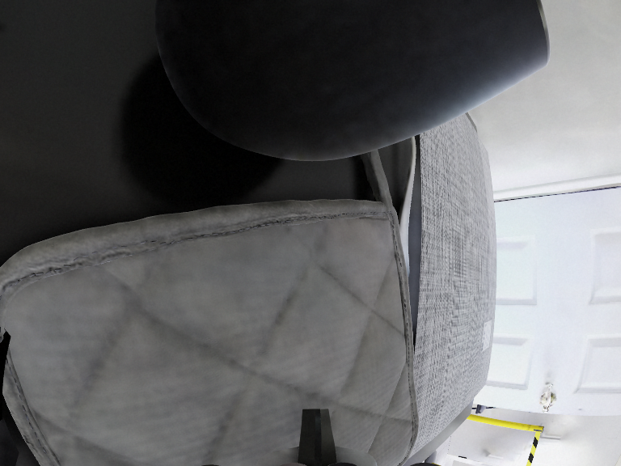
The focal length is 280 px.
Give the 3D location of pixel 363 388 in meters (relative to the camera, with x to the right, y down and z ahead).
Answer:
(0.028, 0.083, 0.131)

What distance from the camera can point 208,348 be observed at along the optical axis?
0.278ft

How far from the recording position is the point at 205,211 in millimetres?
89

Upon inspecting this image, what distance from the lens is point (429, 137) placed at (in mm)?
241

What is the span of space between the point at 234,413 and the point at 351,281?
80mm

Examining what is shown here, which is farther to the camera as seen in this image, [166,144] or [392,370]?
[392,370]

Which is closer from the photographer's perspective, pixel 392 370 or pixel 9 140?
pixel 9 140

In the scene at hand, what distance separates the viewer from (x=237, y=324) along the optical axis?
3.61 inches

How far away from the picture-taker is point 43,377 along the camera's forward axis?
0.150 feet

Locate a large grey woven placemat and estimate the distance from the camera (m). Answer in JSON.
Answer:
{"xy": [464, 188], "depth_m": 0.307}

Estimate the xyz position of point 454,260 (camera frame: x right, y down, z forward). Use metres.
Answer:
(0.148, 0.028, 0.259)

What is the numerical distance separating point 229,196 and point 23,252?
0.08 m

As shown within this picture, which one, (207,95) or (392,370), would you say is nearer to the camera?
(207,95)

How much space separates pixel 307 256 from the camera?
11.8 centimetres

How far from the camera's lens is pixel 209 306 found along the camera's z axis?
8.6cm

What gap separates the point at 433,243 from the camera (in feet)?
0.73

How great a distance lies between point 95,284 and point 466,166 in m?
0.39

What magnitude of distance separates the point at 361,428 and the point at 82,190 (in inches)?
6.77
